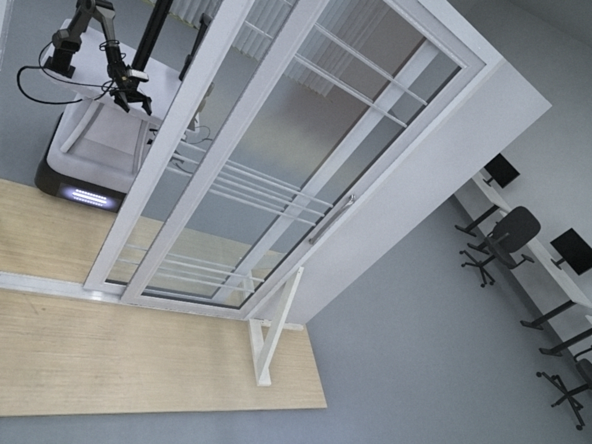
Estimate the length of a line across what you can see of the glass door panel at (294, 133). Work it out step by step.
Physical size ~ 184.6 cm
Edges: (132, 303), (419, 2)
Size in the image = sqrt((419 - 132)**2 + (303 - 2)**2) = 416 px
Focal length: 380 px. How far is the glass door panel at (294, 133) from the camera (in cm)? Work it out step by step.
Distance from the camera = focal length * physical size / size in the image = 380 * 184.6 / 416 = 168.6 cm
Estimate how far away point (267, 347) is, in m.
2.148
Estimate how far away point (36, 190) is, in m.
2.145
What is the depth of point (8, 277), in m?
1.748
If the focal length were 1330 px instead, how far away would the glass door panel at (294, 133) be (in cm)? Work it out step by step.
Distance from the camera = focal length * physical size / size in the image = 1330 * 184.6 / 416 = 590.2 cm
